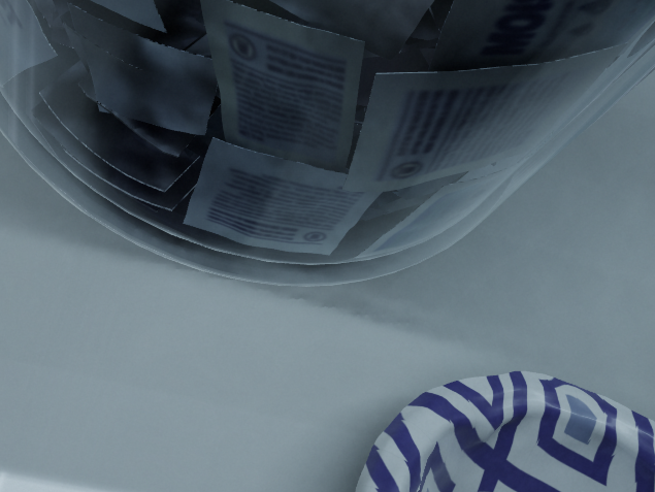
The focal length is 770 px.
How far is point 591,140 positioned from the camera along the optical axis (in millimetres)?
337

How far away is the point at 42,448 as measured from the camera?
207 mm

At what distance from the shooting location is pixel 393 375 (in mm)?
253

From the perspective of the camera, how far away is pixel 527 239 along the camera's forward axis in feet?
0.981

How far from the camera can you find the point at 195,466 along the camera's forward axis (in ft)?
0.717

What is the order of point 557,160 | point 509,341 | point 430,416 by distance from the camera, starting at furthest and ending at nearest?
point 557,160
point 509,341
point 430,416

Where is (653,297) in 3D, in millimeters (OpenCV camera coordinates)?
(130, 21, 309)

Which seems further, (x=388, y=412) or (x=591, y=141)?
(x=591, y=141)

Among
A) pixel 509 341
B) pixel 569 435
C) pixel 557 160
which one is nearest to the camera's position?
pixel 569 435

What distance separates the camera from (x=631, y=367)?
29.0cm

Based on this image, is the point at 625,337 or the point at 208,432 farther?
the point at 625,337

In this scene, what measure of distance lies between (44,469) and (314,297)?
3.80 inches

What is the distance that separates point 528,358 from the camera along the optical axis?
0.275 m

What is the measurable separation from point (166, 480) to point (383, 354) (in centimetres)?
8.1

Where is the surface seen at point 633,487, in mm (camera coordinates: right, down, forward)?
(95, 75, 240)

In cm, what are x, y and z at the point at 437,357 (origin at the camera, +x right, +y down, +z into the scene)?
(3.7, 3.8, 26.2)

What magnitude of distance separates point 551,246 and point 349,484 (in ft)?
0.422

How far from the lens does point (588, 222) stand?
1.032 ft

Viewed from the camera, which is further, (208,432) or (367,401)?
(367,401)

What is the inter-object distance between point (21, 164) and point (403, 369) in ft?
0.452

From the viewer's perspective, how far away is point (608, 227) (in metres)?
0.317

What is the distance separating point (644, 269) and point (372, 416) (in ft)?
0.462

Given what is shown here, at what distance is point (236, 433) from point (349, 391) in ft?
0.129
